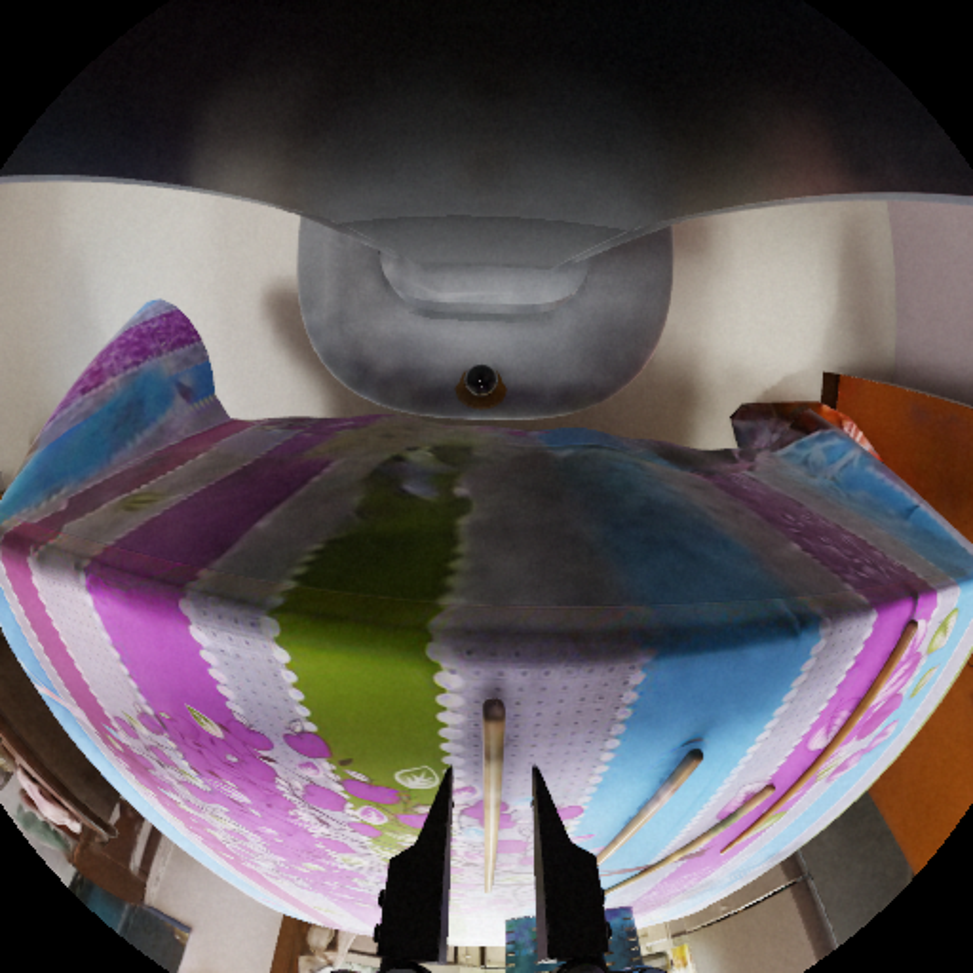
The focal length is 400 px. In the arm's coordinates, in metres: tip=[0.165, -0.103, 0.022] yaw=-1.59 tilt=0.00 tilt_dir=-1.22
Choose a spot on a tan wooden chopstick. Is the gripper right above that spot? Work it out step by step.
Tan wooden chopstick: at (496, 711)
Going straight down, the gripper lands at: (491, 754)
Offset right in the picture ~ 0.001 m
Offset up in the picture ~ 0.021 m
Picture right, in the arm's axes = (cos(yaw), sin(yaw)) = (cos(-1.59), sin(-1.59)) = (-0.019, -1.000)
Picture up, in the arm's axes = (-sin(yaw), cos(yaw)) = (1.000, -0.019)
Move = offset right * picture right + offset up * picture up = 0.001 * (-0.019, -1.000) + 0.021 * (1.000, -0.019) = (0.021, -0.001) m
Goal = tip + move = (0.165, -0.103) + (0.021, -0.001) = (0.186, -0.104) m
Distance to move = sqrt(0.021**2 + (-0.001)**2) = 0.021 m
Lined up (within 0.02 m)? 0.021 >= 0.02, so no
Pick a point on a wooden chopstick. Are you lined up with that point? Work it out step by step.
Wooden chopstick: at (736, 818)
Going straight down, the gripper lands at: (491, 754)
Offset right in the picture ~ 0.142 m
Offset up in the picture ~ -0.119 m
Picture right, in the arm's axes = (cos(yaw), sin(yaw)) = (cos(-1.59), sin(-1.59)) = (-0.019, -1.000)
Picture up, in the arm's axes = (-sin(yaw), cos(yaw)) = (1.000, -0.019)
Move = offset right * picture right + offset up * picture up = 0.142 * (-0.019, -1.000) + (-0.119) * (1.000, -0.019) = (-0.122, -0.140) m
Goal = tip + move = (0.165, -0.103) + (-0.122, -0.140) = (0.043, -0.243) m
Distance to move = sqrt((-0.122)**2 + (-0.140)**2) = 0.186 m
Lined up (within 0.02 m)? 0.186 >= 0.02, so no
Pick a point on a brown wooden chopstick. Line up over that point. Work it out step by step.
Brown wooden chopstick: at (774, 808)
Going straight down, the gripper lands at: (491, 754)
Offset right in the picture ~ 0.183 m
Offset up in the picture ~ -0.137 m
Picture right, in the arm's axes = (cos(yaw), sin(yaw)) = (cos(-1.59), sin(-1.59)) = (-0.019, -1.000)
Picture up, in the arm's axes = (-sin(yaw), cos(yaw)) = (1.000, -0.019)
Move = offset right * picture right + offset up * picture up = 0.183 * (-0.019, -1.000) + (-0.137) * (1.000, -0.019) = (-0.140, -0.180) m
Goal = tip + move = (0.165, -0.103) + (-0.140, -0.180) = (0.025, -0.283) m
Distance to move = sqrt((-0.140)**2 + (-0.180)**2) = 0.228 m
Already lined up (within 0.02 m)? 0.228 >= 0.02, so no
